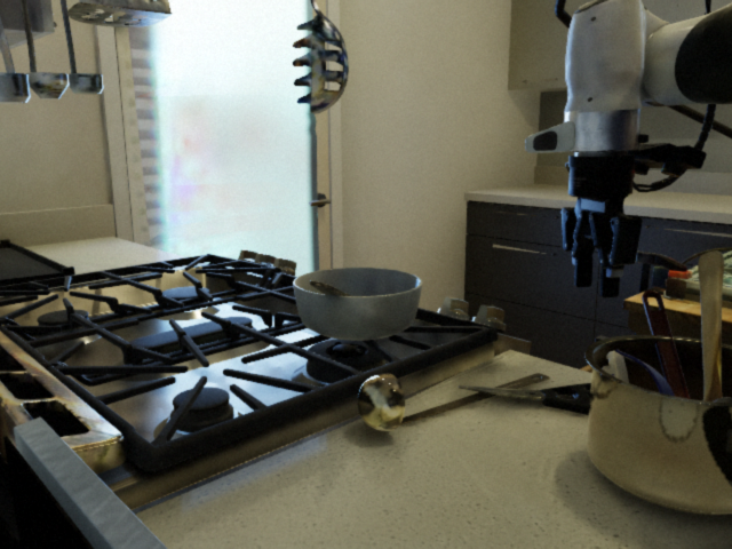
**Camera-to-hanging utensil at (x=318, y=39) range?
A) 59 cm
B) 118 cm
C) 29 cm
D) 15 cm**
A)

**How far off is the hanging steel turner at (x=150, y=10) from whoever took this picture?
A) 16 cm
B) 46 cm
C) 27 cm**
B)

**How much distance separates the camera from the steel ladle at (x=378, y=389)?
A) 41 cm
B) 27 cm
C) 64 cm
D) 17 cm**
C)

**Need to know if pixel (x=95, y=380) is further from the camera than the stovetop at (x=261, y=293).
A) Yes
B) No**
B)

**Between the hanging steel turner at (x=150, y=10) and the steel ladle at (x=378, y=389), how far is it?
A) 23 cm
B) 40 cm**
B)

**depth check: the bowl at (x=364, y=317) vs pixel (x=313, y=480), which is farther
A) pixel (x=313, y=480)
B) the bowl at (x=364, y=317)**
B)

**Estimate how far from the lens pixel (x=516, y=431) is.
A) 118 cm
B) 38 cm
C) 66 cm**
C)

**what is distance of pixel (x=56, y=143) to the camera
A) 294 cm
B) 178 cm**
B)

